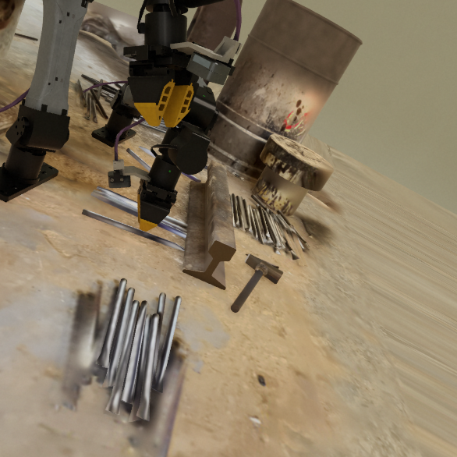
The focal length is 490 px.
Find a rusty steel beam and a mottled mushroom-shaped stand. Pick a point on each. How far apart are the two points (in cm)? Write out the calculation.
Rusty steel beam: pixel (215, 240), depth: about 88.9 cm
Mottled mushroom-shaped stand: pixel (278, 182), depth: about 147.9 cm
Offset across the image: about 27.4 cm
Depth offset = 147.9 - 88.9 = 59.0 cm
Straight-line distance = sqrt(offset across the image^2 + depth offset^2) = sqrt(27.4^2 + 59.0^2) = 65.1 cm
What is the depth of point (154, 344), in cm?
67.5
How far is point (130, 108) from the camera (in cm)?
130.3
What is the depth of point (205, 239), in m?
1.038
